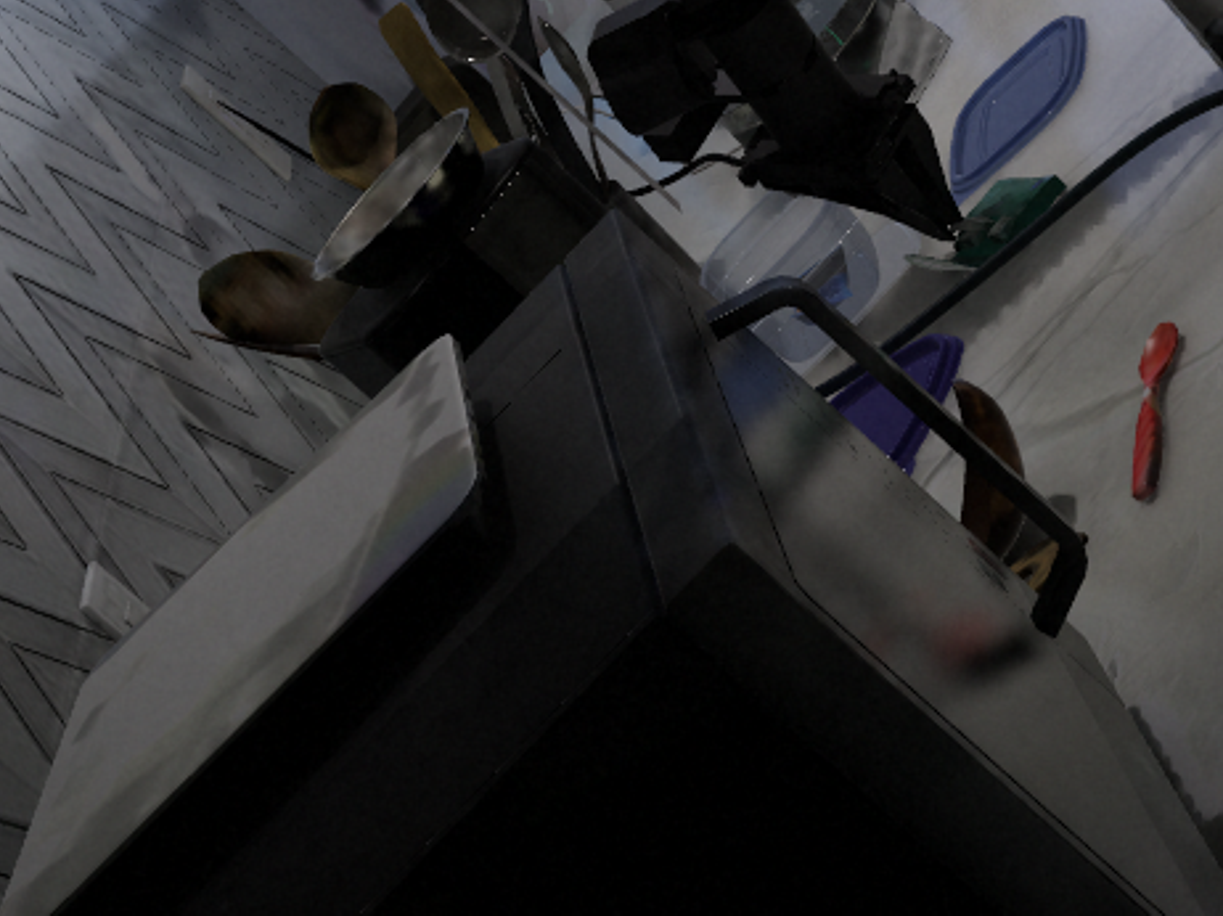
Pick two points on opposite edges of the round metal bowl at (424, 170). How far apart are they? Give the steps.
Real size: about 11.6 cm
Edge pixels: (344, 281), (473, 136)
Size in the image = sqrt((473 - 344)^2 + (281 - 136)^2) = 194 px
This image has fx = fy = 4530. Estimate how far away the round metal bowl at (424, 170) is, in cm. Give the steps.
Distance from the camera = focal length * real size / size in the image = 4530 * 11.6 / 194 = 270.9 cm
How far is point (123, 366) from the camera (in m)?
2.92
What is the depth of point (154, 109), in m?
3.60
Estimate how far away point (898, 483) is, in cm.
198.2
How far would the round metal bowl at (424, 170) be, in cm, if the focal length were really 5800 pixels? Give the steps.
Distance from the camera = focal length * real size / size in the image = 5800 * 11.6 / 194 = 346.8 cm
